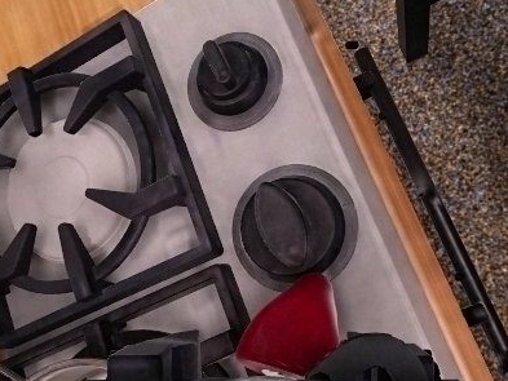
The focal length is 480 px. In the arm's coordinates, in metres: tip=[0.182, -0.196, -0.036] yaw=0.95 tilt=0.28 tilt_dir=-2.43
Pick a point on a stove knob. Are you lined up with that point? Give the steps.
Stove knob: at (246, 70)
Spot straight below the gripper: (276, 356)
Offset right in the image ≈ -0.023 m
Offset up in the image ≈ 0.121 m
Image right, in the arm's axes = (cos(yaw), sin(yaw)) = (cos(0.95), sin(0.95)) = (0.582, 0.813)
Image up, in the arm's axes = (-sin(yaw), cos(yaw)) = (-0.813, 0.582)
Move = offset right × image right + offset up × image up = -0.023 × (0.582, 0.813) + 0.121 × (-0.813, 0.582) = (-0.112, 0.052) m
Target = tip + move = (0.182, -0.196) + (-0.112, 0.052) = (0.070, -0.144) m
Distance to move = √((-0.112)² + 0.052²) = 0.123 m
Lined up (within 0.02 m)? 0.123 ≥ 0.02, so no
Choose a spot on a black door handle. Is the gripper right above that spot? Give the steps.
Black door handle: at (449, 236)
Spot straight below the gripper: (276, 356)
Offset right in the image ≈ 0.067 m
Offset up in the image ≈ 0.051 m
Image right, in the arm's axes = (cos(yaw), sin(yaw)) = (cos(0.95), sin(0.95)) = (0.582, 0.813)
Image up, in the arm's axes = (-sin(yaw), cos(yaw)) = (-0.813, 0.582)
Move = offset right × image right + offset up × image up = 0.067 × (0.582, 0.813) + 0.051 × (-0.813, 0.582) = (-0.002, 0.084) m
Target = tip + move = (0.182, -0.196) + (-0.002, 0.084) = (0.180, -0.112) m
Distance to move = √((-0.002)² + 0.084²) = 0.084 m
Lined up (within 0.02 m)? 0.084 ≥ 0.02, so no
